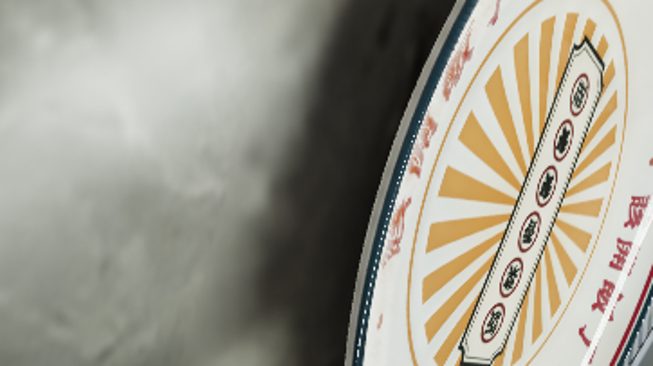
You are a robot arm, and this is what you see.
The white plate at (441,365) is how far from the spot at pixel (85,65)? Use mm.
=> 107 mm
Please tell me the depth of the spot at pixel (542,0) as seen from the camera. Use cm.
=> 14.7 cm
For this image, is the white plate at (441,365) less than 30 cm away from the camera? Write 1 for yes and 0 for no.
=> 1
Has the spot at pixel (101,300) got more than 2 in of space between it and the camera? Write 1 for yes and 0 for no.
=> 1
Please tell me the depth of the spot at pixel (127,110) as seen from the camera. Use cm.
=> 9.2 cm
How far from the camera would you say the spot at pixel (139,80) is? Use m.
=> 0.092 m
